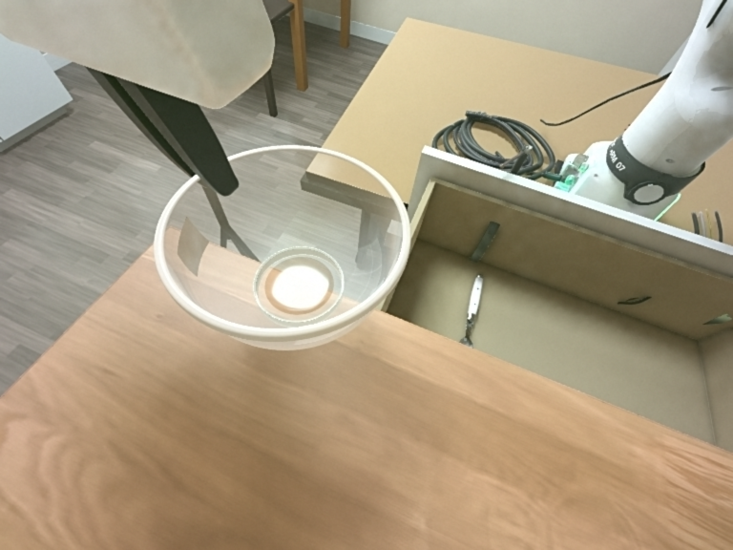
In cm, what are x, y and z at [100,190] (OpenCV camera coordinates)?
(-124.5, -39.6, 153.0)

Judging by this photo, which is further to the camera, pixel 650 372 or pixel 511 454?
pixel 650 372

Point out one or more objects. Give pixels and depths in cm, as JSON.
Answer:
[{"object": "fork", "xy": [469, 327], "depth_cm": 54.0}, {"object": "clear plastic bowl", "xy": [352, 244], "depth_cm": 28.5}]

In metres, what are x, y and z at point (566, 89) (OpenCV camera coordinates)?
(0.515, -0.478, 0.840)

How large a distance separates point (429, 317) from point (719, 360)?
46.4 cm

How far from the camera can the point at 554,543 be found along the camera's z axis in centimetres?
23.5

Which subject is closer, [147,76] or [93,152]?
[147,76]

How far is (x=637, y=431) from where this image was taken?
0.281m

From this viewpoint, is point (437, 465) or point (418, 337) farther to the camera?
point (418, 337)

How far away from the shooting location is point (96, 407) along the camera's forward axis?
25.7cm

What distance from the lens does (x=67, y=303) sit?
4.034ft

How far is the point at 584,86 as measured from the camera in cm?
85.1

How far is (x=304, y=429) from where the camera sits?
260 millimetres

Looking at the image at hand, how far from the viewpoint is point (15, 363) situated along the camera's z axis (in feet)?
3.623

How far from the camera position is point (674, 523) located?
9.74 inches

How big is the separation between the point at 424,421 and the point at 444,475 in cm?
4.0

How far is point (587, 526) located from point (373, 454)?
16.5 centimetres

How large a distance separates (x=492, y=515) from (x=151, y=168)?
1949mm
